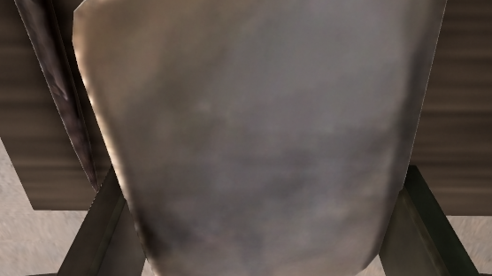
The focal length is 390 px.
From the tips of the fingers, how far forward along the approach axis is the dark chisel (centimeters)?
approx. 5.1 centimetres

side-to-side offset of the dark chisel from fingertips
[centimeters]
left: 7.1 centimetres

